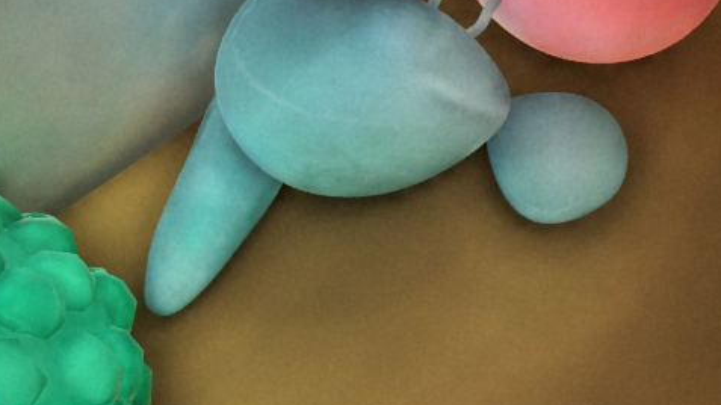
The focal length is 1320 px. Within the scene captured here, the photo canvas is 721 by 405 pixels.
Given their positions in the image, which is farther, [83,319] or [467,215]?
[467,215]

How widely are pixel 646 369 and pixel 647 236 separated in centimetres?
2.1

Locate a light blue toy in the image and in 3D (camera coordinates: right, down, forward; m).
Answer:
(319, 62), at (-0.005, -0.017, 0.164)

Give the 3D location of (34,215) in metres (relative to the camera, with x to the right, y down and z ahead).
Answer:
(-0.040, 0.002, 0.161)

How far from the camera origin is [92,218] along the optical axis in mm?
190

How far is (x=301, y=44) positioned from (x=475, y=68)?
0.074ft

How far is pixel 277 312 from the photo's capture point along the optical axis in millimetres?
179

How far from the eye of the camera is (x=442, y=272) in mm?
181

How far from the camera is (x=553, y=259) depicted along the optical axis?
7.13 inches

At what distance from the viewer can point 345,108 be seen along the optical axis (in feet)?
0.538

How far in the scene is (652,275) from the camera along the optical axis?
7.01 inches

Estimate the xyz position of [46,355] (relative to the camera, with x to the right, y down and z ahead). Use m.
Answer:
(-0.034, 0.017, 0.144)

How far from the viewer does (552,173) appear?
0.580ft

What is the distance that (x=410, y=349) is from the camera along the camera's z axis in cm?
17.4

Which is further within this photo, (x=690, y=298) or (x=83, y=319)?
(x=690, y=298)

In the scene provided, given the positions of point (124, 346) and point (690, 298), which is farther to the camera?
point (690, 298)
